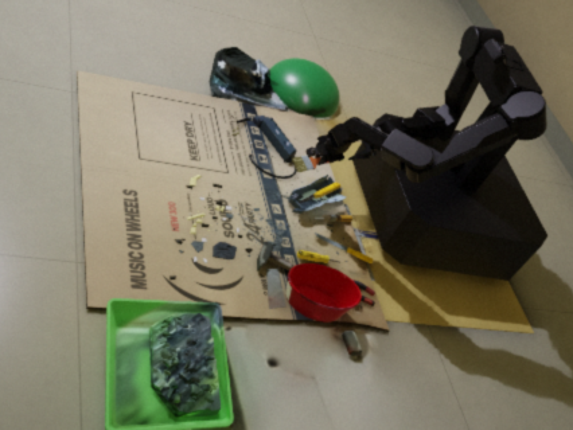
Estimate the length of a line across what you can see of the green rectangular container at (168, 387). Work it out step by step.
True size ≈ 33.9 cm
Opposite edges: (106, 364), (227, 364)
Apparent size = 227 - 106 = 121 px
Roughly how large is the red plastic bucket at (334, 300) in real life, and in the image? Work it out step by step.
True size ≈ 23.6 cm
Opposite edges: (288, 282), (357, 305)
Apparent size = sqrt((357 - 288)^2 + (305 - 282)^2) = 73 px
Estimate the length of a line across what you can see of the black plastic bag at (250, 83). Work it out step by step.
True size ≈ 18.8 cm
Opposite edges: (247, 103), (255, 59)
Apparent size = sqrt((255 - 247)^2 + (103 - 59)^2) = 45 px
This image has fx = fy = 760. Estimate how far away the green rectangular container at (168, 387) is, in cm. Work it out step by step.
Depth = focal length * true size / apparent size = 760 * 33.9 / 121 = 212.9 cm
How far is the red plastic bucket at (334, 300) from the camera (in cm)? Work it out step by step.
Depth = focal length * true size / apparent size = 760 * 23.6 / 73 = 245.7 cm
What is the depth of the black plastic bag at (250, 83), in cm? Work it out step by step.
Depth = focal length * true size / apparent size = 760 * 18.8 / 45 = 317.5 cm
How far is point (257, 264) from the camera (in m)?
2.479
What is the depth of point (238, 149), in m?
2.876
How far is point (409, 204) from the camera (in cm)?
263.7
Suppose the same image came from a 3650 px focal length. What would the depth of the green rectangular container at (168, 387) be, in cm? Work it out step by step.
Depth = focal length * true size / apparent size = 3650 * 33.9 / 121 = 1022.6 cm
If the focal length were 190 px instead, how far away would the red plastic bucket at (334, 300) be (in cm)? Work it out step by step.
Depth = focal length * true size / apparent size = 190 * 23.6 / 73 = 61.4 cm
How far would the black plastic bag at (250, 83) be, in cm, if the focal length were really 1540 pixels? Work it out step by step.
Depth = focal length * true size / apparent size = 1540 * 18.8 / 45 = 643.4 cm
